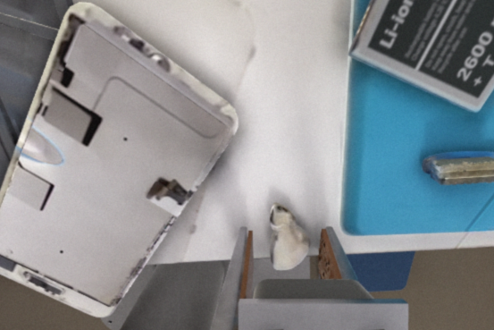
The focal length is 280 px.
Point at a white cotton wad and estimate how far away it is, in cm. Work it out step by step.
Pixel: (284, 235)
Edge pixels: (271, 236), (307, 236)
Span in the image = 307 - 271 = 36 px
Real span ≈ 1.9 cm
Distance = focal length × real span / span in the image = 280 × 1.9 / 36 = 14.8 cm
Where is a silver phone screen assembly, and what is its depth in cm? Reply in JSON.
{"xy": [84, 128], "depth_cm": 12.6}
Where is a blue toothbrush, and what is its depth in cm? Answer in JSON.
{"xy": [444, 172], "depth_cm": 12.3}
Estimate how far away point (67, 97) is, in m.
0.120
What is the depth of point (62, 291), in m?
0.166
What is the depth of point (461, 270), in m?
1.156
